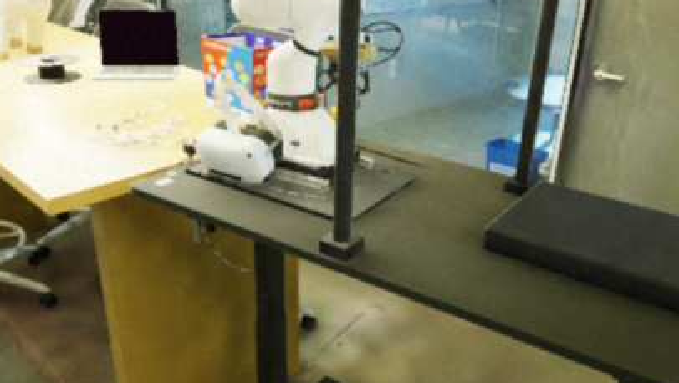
Work out how far the laptop at (129, 35) is from the camera's viewpoint. Maybe 8.0 feet.
I want to know how far point (116, 260) is from the camera. 5.3 feet.
Depth reading at the flat black box at (567, 224)? I'd say 3.7 feet.
How much farther from the viewer is point (122, 5) than point (310, 335)? Something like 1.7 feet.
So how far away from us is the filament spool at (47, 62) in this picture? It's roughly 7.3 feet from the lens.
